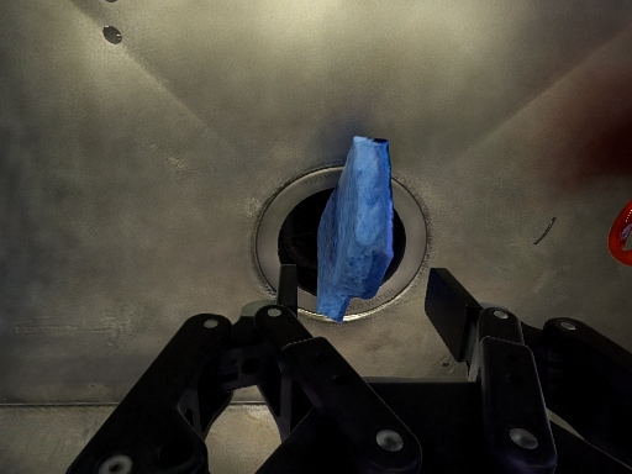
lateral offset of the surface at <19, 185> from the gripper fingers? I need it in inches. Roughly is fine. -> Left 7 inches
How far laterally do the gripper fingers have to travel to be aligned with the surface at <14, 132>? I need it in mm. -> Left 182 millimetres
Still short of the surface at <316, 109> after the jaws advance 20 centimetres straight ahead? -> Nope
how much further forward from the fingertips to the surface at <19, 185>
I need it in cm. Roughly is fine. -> 8 centimetres
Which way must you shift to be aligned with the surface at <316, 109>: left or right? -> Left
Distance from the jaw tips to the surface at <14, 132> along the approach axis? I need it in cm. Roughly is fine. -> 8 centimetres
